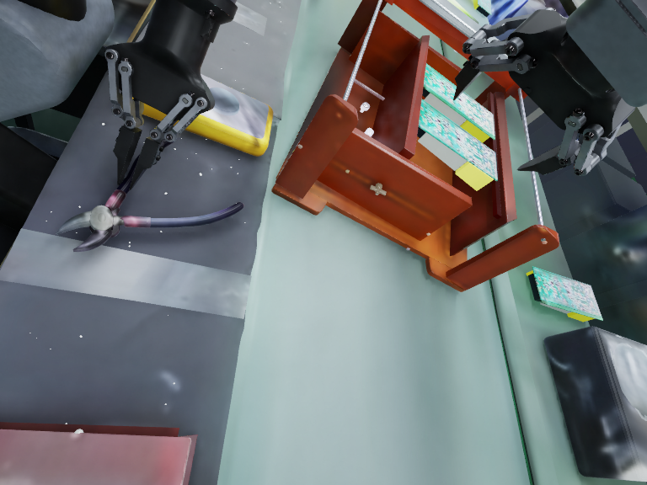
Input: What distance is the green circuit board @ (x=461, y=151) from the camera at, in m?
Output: The green circuit board @ (x=461, y=151) sits about 0.521 meters away.
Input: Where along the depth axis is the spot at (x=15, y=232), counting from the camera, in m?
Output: Estimated at 0.763 meters.
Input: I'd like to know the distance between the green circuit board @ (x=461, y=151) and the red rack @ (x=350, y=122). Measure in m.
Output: I get 0.234 meters.
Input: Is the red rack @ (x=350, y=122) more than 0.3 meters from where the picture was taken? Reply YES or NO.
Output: YES
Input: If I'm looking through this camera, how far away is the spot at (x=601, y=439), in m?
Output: About 0.506 meters.
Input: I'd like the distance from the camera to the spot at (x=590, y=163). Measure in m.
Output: I'd estimate 0.268 meters.
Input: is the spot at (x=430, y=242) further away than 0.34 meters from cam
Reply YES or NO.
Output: YES
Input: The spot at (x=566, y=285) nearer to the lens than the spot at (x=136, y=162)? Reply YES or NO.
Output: NO
